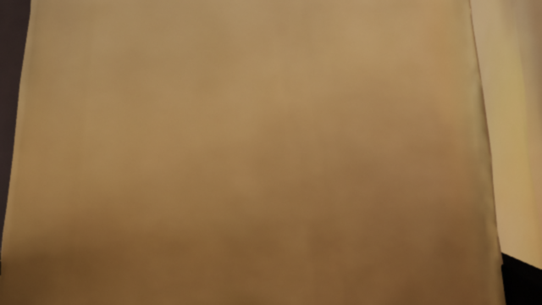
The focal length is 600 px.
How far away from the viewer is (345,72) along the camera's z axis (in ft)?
0.32

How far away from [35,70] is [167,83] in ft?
0.07

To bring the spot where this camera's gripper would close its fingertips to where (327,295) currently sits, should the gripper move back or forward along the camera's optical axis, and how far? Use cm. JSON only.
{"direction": "back", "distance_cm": 1.8}

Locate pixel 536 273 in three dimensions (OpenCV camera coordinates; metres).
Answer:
(0.037, 0.017, 0.084)

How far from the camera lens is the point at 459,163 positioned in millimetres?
93

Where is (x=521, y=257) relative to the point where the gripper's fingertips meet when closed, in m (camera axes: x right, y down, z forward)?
(0.048, -0.003, 0.003)

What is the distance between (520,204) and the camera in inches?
4.24

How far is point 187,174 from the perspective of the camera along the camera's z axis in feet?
0.30

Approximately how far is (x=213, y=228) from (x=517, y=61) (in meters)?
0.06

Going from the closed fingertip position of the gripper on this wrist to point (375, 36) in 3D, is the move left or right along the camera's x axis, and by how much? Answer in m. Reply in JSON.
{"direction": "right", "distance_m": 0.020}

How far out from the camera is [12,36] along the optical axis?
0.518 feet

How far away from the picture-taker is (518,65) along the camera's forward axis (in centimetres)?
10.9

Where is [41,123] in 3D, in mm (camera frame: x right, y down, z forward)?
(-36, -5, 95)

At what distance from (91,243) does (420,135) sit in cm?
5.3

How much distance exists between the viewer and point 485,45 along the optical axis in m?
0.12

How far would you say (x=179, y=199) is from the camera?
0.299 ft

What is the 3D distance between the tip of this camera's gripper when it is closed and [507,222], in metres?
0.05

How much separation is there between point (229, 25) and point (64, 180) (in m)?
0.04

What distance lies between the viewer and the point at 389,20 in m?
0.10

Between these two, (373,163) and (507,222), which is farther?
(507,222)

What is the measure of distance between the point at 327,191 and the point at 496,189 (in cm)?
4.5

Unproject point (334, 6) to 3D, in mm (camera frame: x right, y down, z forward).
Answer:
(11, -25, 100)
